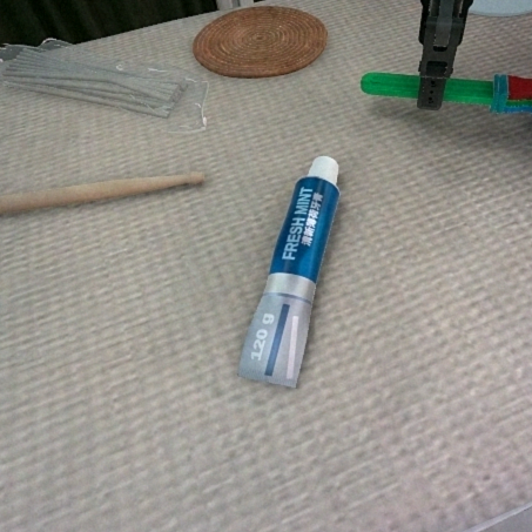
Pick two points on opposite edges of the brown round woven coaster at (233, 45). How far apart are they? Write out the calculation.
Real size ≈ 16.4 cm
Edges: (192, 42), (326, 42)
Size in pixels = 326 - 192 = 134 px
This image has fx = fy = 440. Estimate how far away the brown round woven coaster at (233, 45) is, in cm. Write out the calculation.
Depth = focal length · real size / size in pixels = 440 · 16.4 / 134 = 53.9 cm
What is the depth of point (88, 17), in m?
0.65
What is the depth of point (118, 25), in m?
0.68
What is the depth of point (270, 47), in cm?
51.6
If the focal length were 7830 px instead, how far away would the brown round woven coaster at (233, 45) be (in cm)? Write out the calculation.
Depth = focal length · real size / size in pixels = 7830 · 16.4 / 134 = 958.3 cm
